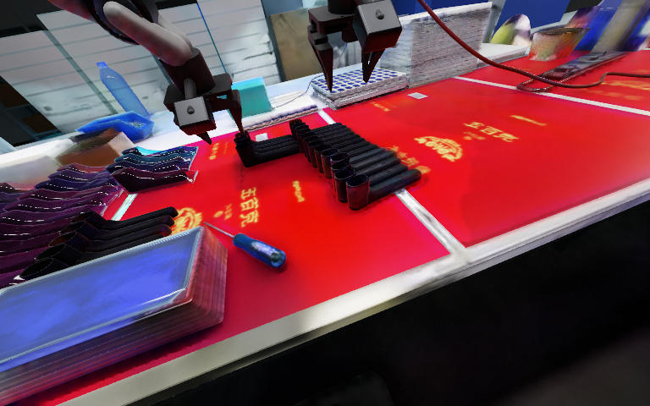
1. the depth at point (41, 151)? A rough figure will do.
around 52cm
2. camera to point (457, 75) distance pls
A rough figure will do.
around 72cm
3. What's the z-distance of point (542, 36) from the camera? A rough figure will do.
around 67cm
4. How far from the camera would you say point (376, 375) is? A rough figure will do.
around 57cm
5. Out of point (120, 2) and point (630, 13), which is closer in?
point (120, 2)
